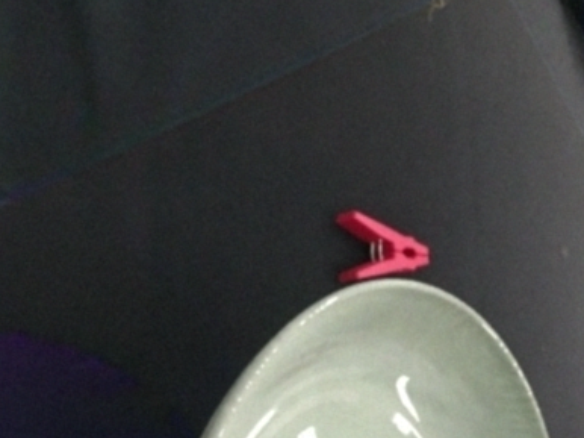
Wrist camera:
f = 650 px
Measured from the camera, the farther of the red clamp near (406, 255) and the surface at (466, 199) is the surface at (466, 199).
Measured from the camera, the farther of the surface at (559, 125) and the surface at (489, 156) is the surface at (559, 125).
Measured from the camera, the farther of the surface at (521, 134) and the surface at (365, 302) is the surface at (521, 134).
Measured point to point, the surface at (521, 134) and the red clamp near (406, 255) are 0.160 meters apart.
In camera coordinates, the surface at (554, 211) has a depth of 0.463 meters.
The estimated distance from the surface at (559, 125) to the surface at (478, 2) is 0.109 meters.
